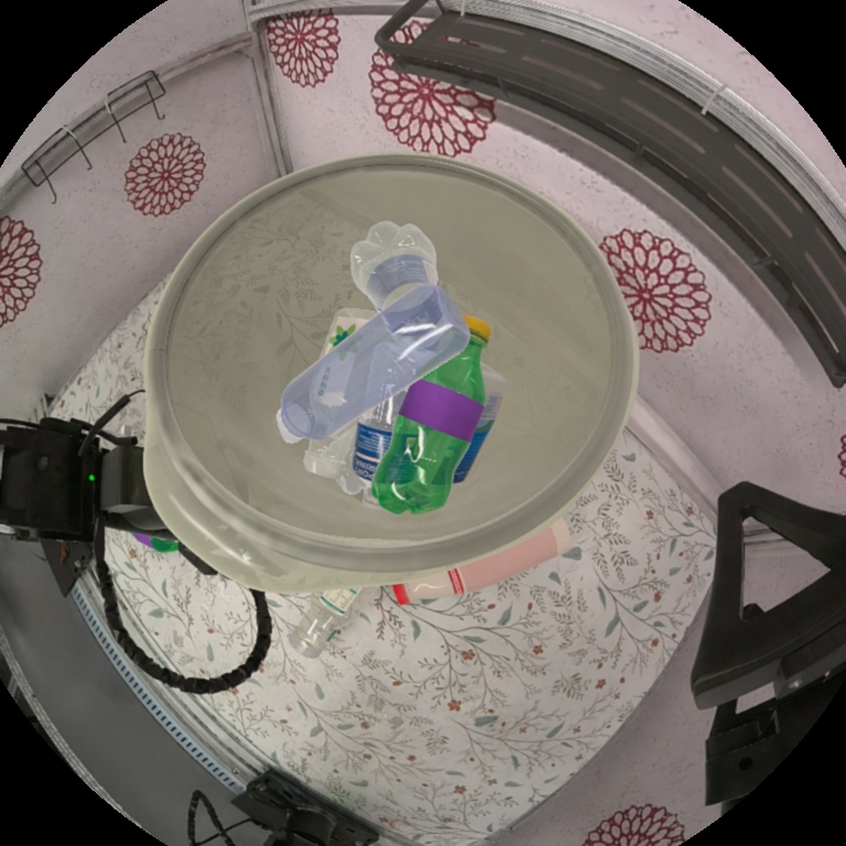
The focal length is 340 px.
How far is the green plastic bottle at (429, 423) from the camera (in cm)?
25.0
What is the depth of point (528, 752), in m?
0.294
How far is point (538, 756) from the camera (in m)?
0.291
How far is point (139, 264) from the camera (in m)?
0.472
